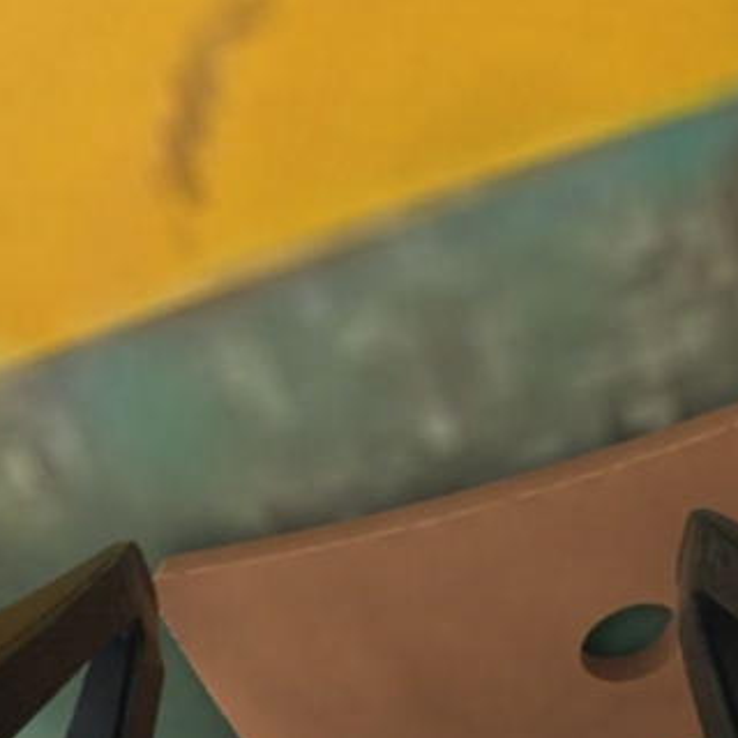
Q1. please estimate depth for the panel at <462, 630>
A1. 5.6 in

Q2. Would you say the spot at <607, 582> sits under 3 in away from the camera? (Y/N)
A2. N

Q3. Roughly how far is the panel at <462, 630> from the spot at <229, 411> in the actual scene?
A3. 2.7 in

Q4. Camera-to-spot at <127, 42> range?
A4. 4.5 in

